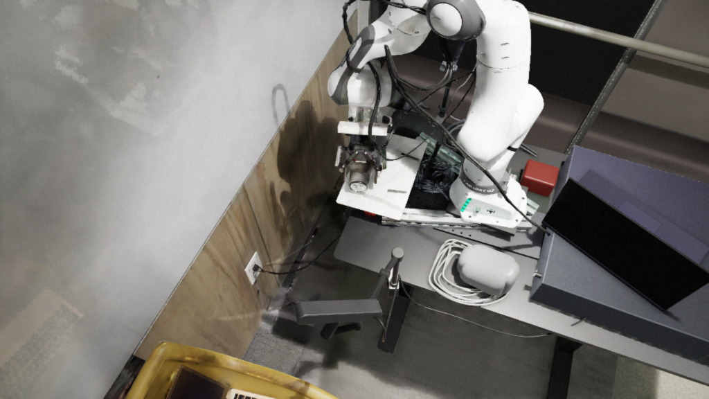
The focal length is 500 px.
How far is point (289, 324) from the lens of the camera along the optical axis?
2265 mm

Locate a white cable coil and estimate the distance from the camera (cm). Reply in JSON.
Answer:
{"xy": [455, 298], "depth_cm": 138.4}

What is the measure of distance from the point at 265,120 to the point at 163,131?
1.649 ft

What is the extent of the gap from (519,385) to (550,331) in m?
0.909

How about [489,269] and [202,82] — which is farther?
[489,269]

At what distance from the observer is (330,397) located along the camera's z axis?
4.530 feet

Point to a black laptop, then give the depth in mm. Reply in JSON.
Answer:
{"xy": [628, 252], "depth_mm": 1192}

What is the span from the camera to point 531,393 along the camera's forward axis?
6.918ft

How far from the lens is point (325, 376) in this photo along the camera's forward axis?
7.042ft

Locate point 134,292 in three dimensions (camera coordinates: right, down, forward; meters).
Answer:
(-0.535, 0.227, 1.223)

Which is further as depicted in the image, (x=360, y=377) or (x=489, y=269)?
(x=360, y=377)

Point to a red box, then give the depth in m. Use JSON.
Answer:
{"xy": [534, 176], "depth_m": 1.501}

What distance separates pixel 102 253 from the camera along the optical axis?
1.057m

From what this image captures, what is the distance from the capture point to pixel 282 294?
2.341m

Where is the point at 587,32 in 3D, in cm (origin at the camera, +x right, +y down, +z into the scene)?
(88.6, -63.6, 190.9)

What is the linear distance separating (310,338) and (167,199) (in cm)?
121.4

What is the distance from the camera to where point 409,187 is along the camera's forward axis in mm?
1508

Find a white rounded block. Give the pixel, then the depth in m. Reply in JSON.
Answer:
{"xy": [471, 261], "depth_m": 1.345}

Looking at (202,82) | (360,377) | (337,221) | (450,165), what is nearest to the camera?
(202,82)

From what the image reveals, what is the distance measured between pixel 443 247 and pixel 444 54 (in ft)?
1.939

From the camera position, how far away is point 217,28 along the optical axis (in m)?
1.171
